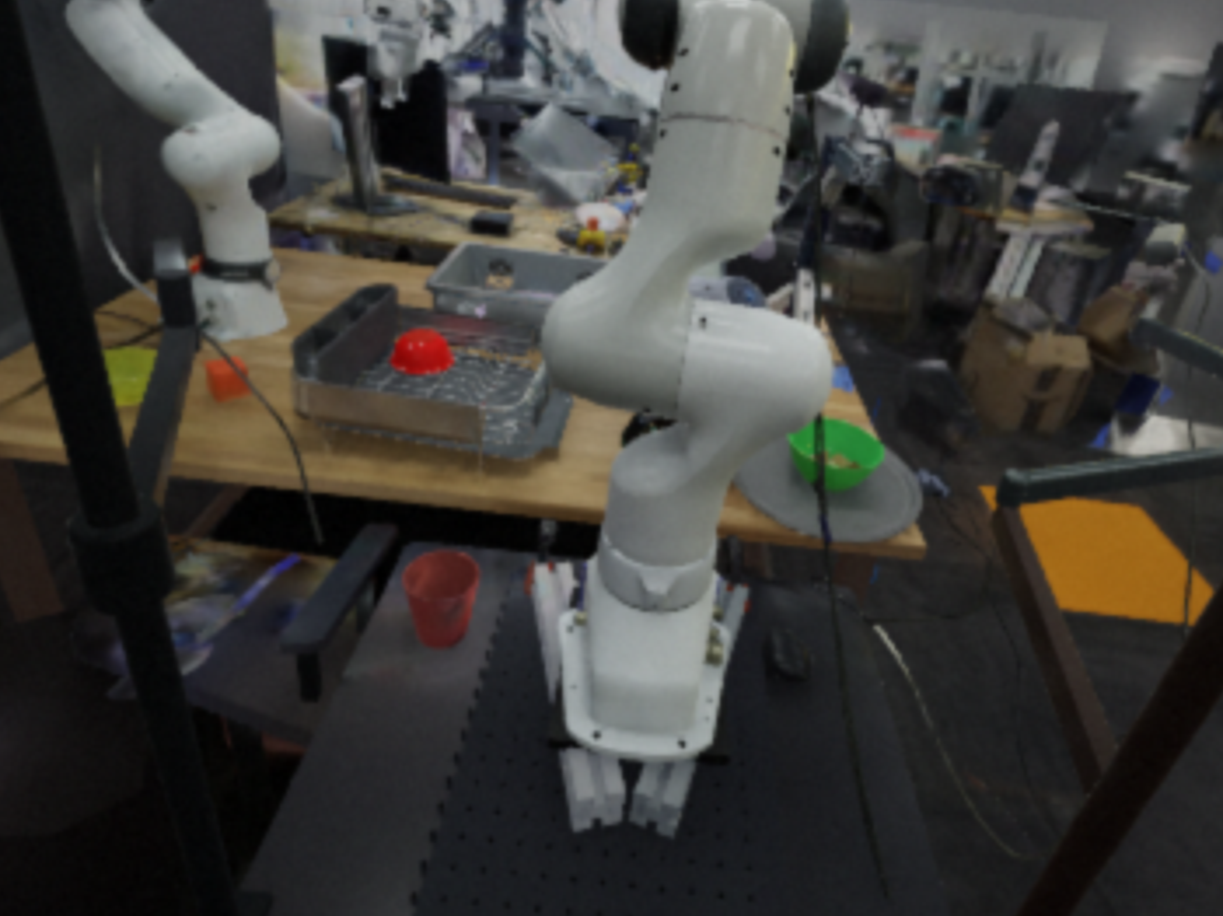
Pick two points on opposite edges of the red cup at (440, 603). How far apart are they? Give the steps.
True span ≈ 10.6 cm
Endpoints: (440, 552), (440, 649)
Span in pixels = 649 - 552 = 97 px
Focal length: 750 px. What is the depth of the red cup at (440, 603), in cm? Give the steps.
Distance from the camera = focal length · true span / span in pixels = 750 · 10.6 / 97 = 82.0 cm
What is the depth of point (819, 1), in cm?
66.2
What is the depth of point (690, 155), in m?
0.59
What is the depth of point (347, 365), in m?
1.20
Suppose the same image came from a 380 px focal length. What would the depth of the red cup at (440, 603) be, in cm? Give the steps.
Distance from the camera = focal length · true span / span in pixels = 380 · 10.6 / 97 = 41.5 cm
